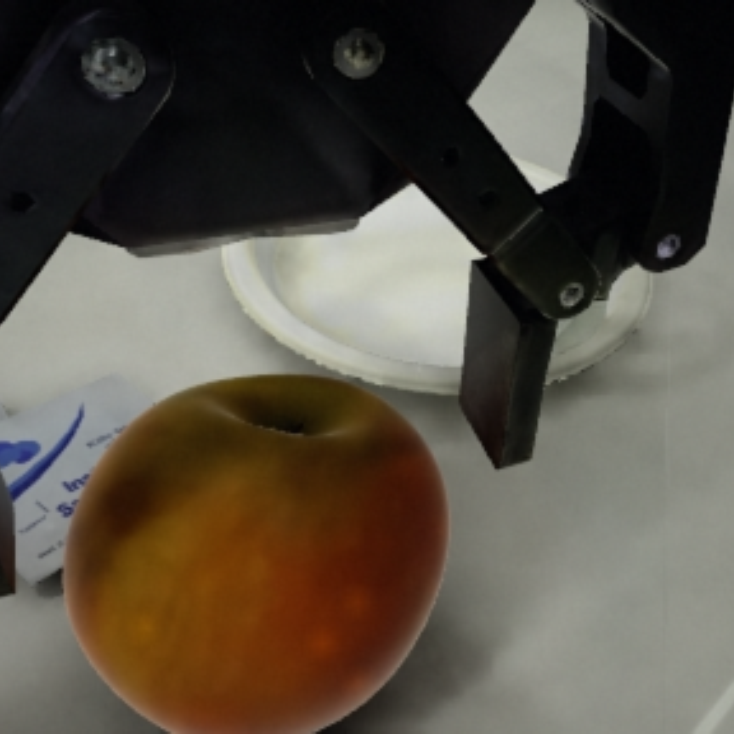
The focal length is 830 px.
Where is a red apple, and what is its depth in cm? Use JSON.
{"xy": [266, 612], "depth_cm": 14.1}
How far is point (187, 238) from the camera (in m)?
0.107
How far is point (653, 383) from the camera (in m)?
0.276
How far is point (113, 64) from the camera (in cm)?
8.3
